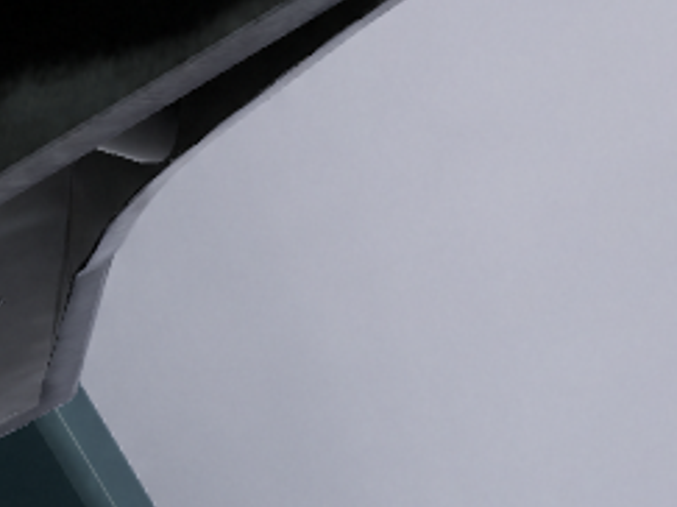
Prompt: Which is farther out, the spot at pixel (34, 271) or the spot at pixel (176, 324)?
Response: The spot at pixel (176, 324).

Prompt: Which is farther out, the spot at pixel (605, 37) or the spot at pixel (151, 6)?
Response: The spot at pixel (605, 37).

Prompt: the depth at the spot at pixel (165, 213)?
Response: 99.3cm.

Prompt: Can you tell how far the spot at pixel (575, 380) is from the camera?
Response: 94.7cm.

